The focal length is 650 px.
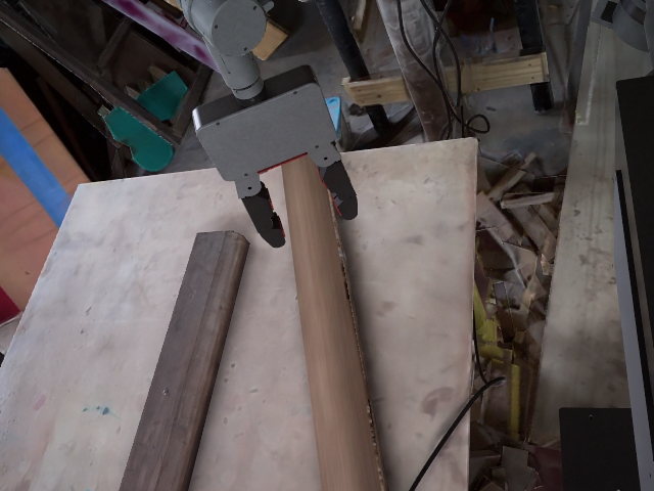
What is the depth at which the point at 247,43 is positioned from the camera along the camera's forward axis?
0.70 meters

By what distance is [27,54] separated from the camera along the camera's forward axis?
2482 mm

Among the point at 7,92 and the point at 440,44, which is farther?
the point at 7,92

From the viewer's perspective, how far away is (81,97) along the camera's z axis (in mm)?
2640

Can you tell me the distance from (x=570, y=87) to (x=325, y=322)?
1444 millimetres

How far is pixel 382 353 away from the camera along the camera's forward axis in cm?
107.8

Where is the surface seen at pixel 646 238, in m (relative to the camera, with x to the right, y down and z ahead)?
(0.198, -0.004, 0.405)

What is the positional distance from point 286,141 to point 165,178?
0.68 meters

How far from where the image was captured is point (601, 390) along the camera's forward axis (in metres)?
1.60

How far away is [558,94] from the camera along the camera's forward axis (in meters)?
2.20

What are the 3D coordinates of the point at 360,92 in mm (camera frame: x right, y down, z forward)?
(110, -506, 2164)

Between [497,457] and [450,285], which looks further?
[497,457]

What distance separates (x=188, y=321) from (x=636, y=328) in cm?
89.5

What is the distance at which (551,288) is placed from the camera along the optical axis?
178.2cm

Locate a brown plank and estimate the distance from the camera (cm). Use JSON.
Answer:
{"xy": [339, 428], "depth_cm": 100.5}

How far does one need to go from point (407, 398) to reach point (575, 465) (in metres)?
0.47

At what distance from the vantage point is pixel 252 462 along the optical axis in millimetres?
1053

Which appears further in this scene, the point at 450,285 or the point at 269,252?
the point at 269,252
